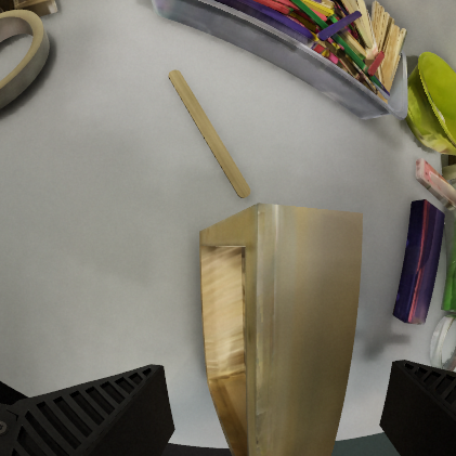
Q1. sideways + vertical offset from gripper axis to the grey plastic stick tray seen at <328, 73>
Use a full sentence.
A1. Centering the claw on the grey plastic stick tray means moving it 0.045 m right and 0.182 m up.

Q2. Can you tell me the distance from the gripper's fingers to the long pale pink box seen at <428, 174>? Reply in plain English.
A2. Straight-line range from the fingertips to the long pale pink box seen at <428, 174>: 0.264 m.

Q3. How far does pixel <398, 0> sit from the gripper fingertips? Tell me briefly.
A3. Straight-line range from the fingertips to pixel <398, 0>: 0.340 m.

Q4. For alignment with pixel <455, 278>, would you move the gripper left or right? Use a full sentence.
A4. In this image, pixel <455, 278> sits on the gripper's right.

Q5. What advance is still needed to bring the fingertips level with the grey plastic stick tray? Use a full sentence.
A5. Along where the gripper points, the separation between its tips and the grey plastic stick tray is 0.090 m.

